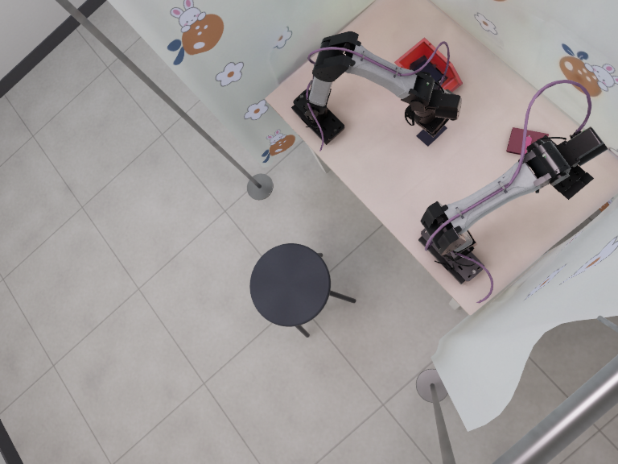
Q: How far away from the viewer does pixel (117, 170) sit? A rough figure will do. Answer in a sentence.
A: I'd estimate 2.7 meters.
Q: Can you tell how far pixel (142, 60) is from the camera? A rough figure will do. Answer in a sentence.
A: It's about 2.8 meters away.
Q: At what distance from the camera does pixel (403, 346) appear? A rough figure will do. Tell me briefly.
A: Depth: 2.1 meters.
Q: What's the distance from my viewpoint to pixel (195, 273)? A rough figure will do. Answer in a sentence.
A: Its depth is about 2.4 meters.
